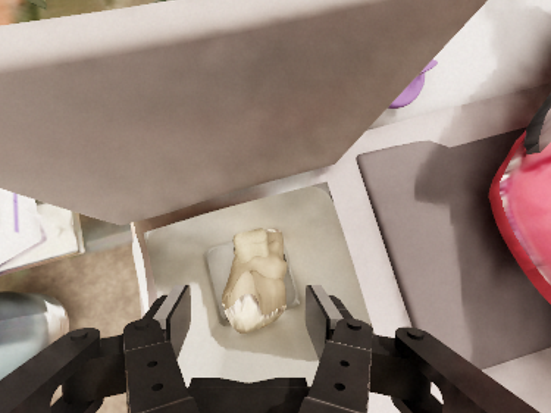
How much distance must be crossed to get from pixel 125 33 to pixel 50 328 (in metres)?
0.928

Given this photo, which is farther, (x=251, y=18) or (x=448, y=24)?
(x=448, y=24)

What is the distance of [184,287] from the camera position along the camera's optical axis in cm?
13.8

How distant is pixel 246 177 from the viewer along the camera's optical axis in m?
0.221

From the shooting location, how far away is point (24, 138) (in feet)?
0.323

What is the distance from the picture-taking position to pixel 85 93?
0.282 feet

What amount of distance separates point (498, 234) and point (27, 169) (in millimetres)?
330

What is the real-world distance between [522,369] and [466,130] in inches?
8.03

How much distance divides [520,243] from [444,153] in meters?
0.092

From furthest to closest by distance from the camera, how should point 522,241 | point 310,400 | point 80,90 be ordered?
point 522,241 → point 80,90 → point 310,400

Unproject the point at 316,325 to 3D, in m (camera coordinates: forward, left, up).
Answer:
(0.129, -0.016, -0.050)

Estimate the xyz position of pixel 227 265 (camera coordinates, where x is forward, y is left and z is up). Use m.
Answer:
(0.595, 0.102, -0.116)

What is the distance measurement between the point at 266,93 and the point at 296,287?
52.4 cm

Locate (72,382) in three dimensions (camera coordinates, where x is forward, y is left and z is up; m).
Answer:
(0.088, 0.063, -0.054)

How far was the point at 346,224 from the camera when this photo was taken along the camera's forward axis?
0.860 feet

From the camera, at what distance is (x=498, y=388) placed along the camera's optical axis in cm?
8.0

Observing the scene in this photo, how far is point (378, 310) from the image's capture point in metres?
0.256

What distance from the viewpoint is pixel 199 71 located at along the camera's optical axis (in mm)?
92

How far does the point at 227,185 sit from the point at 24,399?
0.174 meters

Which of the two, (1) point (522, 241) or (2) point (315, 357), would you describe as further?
(2) point (315, 357)

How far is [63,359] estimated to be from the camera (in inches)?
3.18

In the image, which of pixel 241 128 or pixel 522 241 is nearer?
pixel 241 128

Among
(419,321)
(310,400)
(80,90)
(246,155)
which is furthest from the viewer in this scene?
(419,321)
